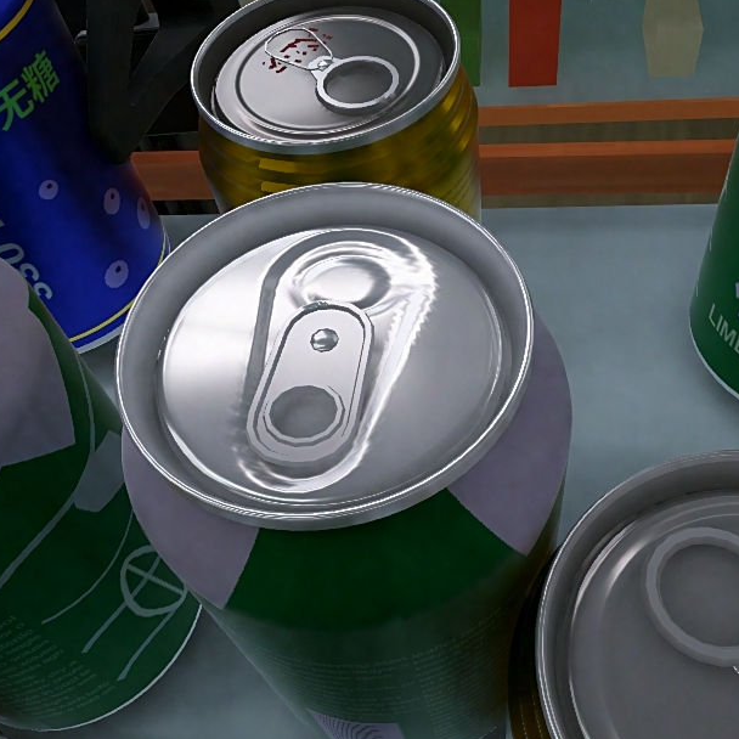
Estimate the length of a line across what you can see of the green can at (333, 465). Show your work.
Physical span: about 5.6 cm
Endpoints: (121, 438), (562, 496)
Span in the image = sqrt((562 - 121)^2 + (496 - 438)^2) = 445 px
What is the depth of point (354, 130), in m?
0.17
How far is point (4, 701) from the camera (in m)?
0.17
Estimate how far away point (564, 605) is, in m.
0.11
